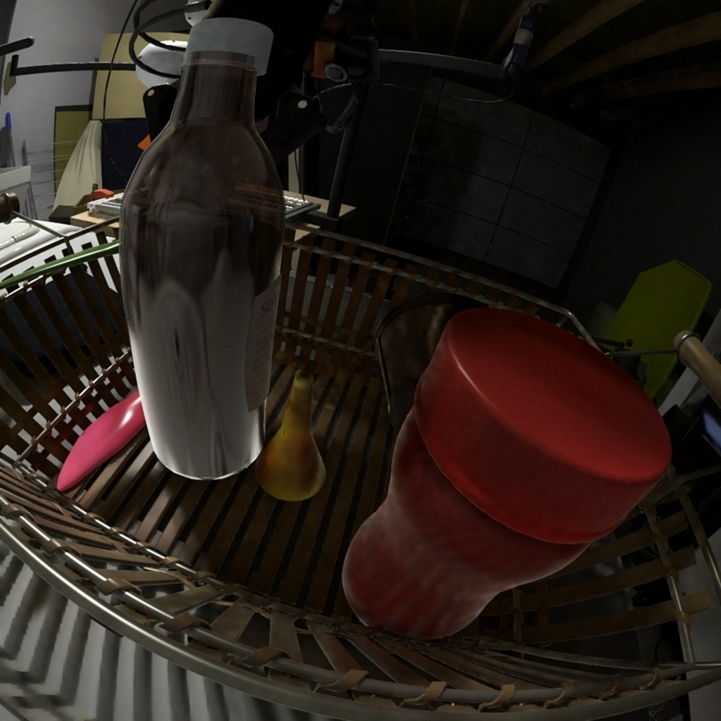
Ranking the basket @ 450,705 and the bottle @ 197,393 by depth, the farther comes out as the bottle.
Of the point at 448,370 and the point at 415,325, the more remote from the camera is the point at 415,325.
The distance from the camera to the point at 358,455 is 20.3 cm.
